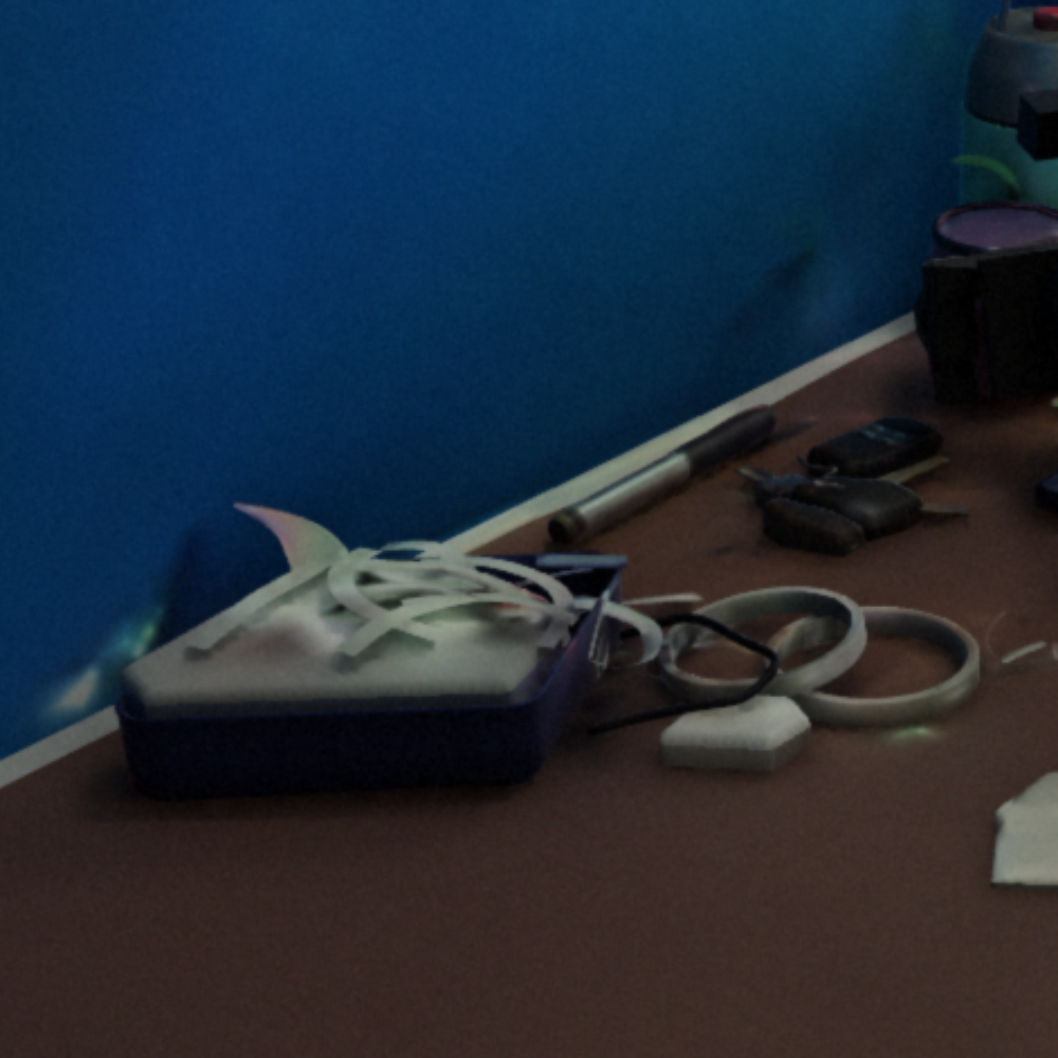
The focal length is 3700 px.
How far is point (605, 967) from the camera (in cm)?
132.6
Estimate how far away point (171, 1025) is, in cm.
129.1
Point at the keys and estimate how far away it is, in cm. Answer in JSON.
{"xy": [782, 506], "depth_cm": 164.5}
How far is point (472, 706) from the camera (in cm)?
142.5
